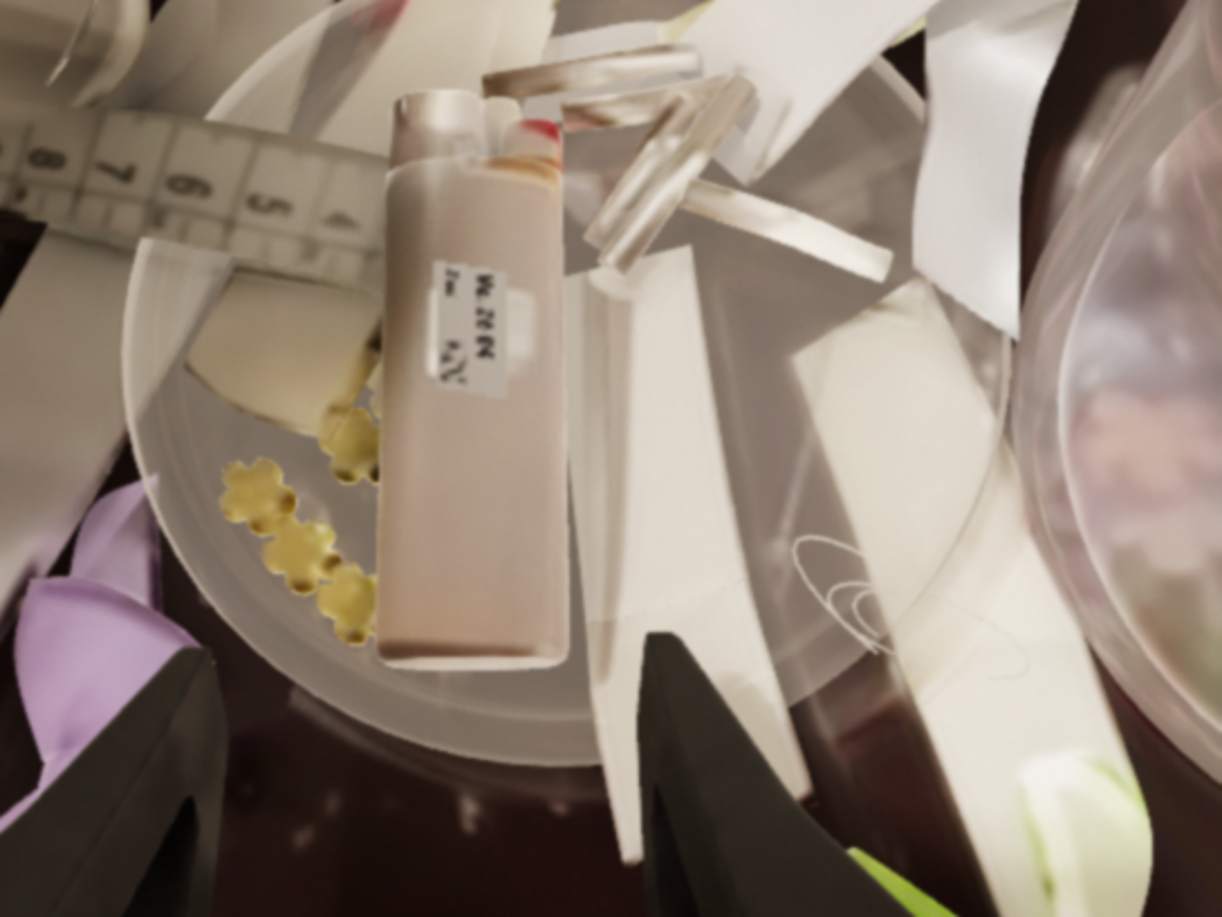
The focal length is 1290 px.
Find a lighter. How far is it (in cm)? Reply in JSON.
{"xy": [451, 312], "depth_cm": 16.2}
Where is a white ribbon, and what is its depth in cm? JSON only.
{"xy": [967, 209], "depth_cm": 16.9}
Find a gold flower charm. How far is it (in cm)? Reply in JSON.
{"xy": [292, 552], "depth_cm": 16.8}
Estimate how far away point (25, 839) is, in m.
0.097
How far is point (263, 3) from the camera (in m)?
0.194
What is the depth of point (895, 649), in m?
0.172
